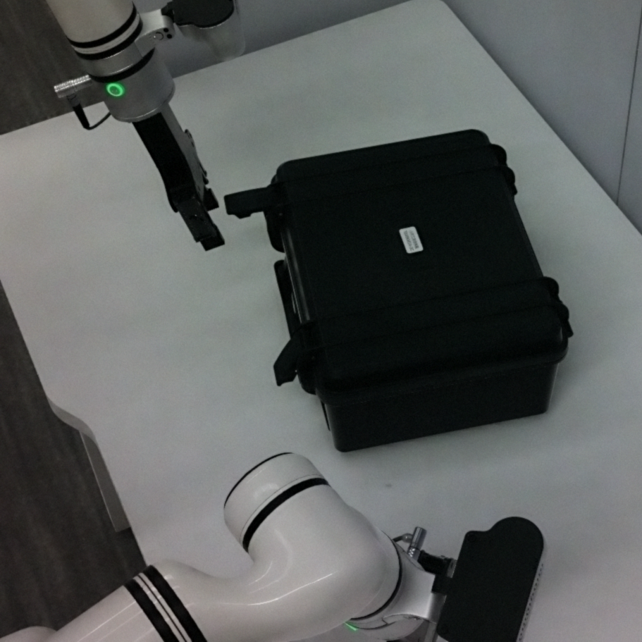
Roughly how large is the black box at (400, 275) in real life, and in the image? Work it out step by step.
Physical size ~ 28.0 cm
Opposite edges: (374, 146), (432, 435)
Size in pixels = sqrt((432 - 374)**2 + (435 - 146)**2) = 295 px
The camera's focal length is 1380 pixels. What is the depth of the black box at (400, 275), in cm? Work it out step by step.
Distance from the camera = focal length * physical size / size in pixels = 1380 * 28.0 / 295 = 131.0 cm
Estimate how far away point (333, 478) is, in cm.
121.4
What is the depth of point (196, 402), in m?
1.276
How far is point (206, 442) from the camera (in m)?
1.246
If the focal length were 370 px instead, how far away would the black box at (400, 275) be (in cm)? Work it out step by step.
Distance from the camera = focal length * physical size / size in pixels = 370 * 28.0 / 295 = 35.1 cm
